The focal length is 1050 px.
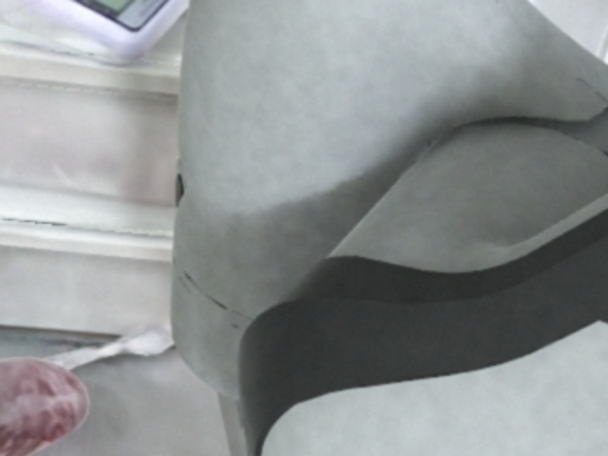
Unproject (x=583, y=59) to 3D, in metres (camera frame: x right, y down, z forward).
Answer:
(0.081, -0.049, 0.306)

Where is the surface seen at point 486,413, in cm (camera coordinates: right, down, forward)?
(3.8, 3.9, 21.5)

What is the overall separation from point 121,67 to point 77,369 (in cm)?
24.5

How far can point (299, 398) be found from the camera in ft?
0.779

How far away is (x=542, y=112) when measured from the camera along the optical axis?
0.956 ft

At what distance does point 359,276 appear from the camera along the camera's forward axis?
9.54 inches

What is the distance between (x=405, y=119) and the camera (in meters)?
0.308

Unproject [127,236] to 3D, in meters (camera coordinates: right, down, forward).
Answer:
(-0.106, 0.006, 0.650)

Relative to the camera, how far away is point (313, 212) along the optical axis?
1.062ft

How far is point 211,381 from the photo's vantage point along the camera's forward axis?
1.277 ft

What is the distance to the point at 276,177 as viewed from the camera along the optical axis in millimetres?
317

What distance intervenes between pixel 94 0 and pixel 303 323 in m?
0.359

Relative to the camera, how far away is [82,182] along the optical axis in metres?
0.628

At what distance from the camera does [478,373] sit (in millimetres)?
214

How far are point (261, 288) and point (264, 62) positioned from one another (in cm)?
8.5

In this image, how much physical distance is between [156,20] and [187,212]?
8.98 inches
